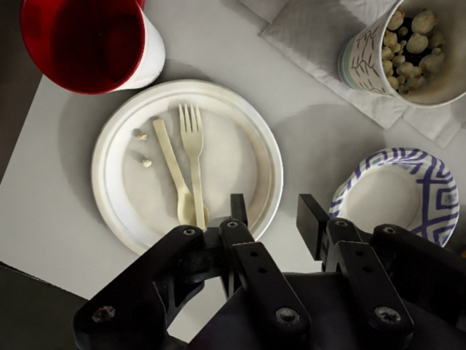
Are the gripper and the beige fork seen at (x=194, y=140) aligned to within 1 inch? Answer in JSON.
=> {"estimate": false}
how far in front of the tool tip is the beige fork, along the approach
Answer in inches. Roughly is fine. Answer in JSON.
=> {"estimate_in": 7}
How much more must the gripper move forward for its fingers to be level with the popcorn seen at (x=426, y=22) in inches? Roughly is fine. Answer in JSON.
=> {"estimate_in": 4}
